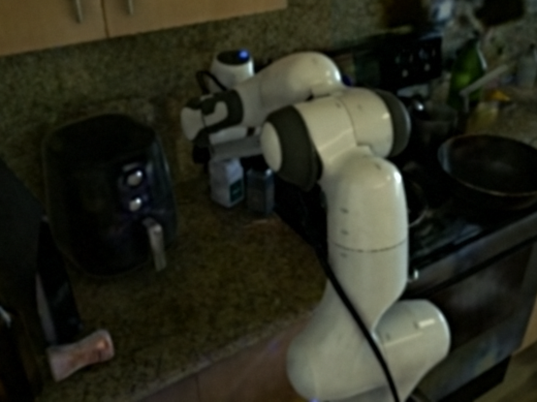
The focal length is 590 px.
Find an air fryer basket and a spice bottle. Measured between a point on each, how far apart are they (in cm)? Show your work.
Air fryer basket: at (134, 247), depth ≈ 136.9 cm
Spice bottle: at (264, 204), depth ≈ 160.1 cm
Gap in the image plane ≈ 30.0 cm
Depth gap = 160.1 − 136.9 = 23.2 cm
Distance = √(gap in the image plane² + depth gap²) = √(30.0² + 23.2²) = 37.9 cm
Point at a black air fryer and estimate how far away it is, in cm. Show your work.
Location: (86, 167)
Edge pixels: (47, 209), (170, 179)
Apparent span = √((170 − 47)² + (209 − 179)²) = 127 px
True span ≈ 29.3 cm
Depth = focal length × true span / apparent span = 590 × 29.3 / 127 = 136.1 cm
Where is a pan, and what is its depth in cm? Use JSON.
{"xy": [525, 175], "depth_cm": 174.2}
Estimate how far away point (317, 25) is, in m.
1.779
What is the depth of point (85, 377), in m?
1.161
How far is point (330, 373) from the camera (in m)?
0.803
